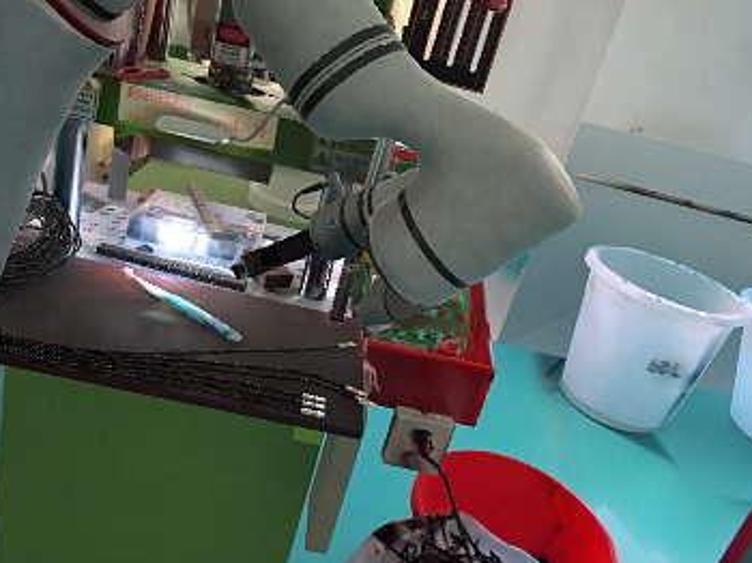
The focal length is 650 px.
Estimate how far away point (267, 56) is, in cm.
35.9
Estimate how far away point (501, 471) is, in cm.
151.4
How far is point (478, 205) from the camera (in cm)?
32.5
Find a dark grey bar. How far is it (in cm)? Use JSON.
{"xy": [112, 250], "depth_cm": 90.4}
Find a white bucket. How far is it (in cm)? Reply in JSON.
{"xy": [662, 327], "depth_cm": 226.7}
